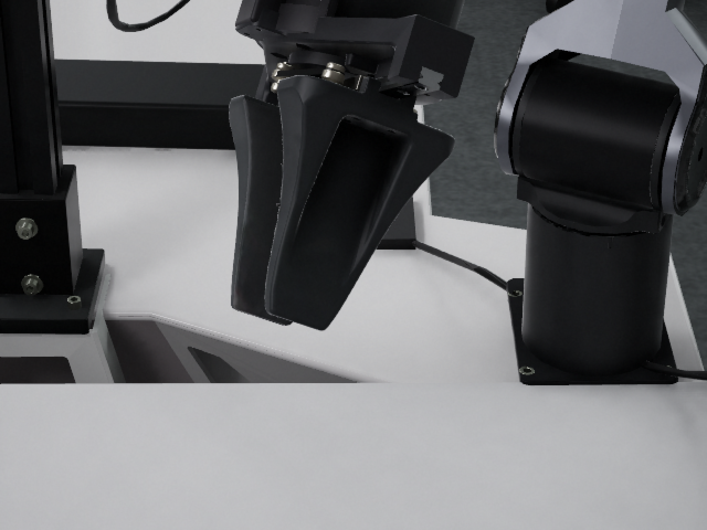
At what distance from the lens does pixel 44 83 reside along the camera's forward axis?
936mm

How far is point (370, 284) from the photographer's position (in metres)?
1.03

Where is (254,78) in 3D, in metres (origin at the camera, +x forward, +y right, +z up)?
(1.181, -0.064, 0.121)

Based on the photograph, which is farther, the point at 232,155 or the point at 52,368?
the point at 232,155

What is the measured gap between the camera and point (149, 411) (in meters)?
0.89

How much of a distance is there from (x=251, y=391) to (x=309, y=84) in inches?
15.02

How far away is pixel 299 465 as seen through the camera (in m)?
0.85

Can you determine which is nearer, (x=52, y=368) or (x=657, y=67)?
(x=657, y=67)

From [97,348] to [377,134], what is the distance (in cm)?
45.5

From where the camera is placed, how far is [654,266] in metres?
0.89

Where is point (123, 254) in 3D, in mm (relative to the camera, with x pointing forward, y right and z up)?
(1053, -134, 6)

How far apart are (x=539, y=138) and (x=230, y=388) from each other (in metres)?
0.20

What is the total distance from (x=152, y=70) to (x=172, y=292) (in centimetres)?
22.6

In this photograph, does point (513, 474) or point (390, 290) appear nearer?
point (513, 474)

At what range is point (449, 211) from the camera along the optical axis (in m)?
2.56

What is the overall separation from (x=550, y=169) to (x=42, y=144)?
27.2 centimetres

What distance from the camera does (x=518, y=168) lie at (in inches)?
34.63

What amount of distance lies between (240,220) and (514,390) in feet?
1.11

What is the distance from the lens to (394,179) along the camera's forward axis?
22.06 inches

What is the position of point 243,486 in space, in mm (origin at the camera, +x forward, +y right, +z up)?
(842, -51, -103)

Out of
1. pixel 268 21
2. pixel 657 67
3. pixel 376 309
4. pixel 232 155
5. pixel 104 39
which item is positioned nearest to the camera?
pixel 268 21

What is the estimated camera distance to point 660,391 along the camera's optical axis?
0.90 metres

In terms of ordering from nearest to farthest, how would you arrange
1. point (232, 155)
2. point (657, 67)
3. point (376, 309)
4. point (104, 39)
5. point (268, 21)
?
point (268, 21), point (657, 67), point (376, 309), point (232, 155), point (104, 39)
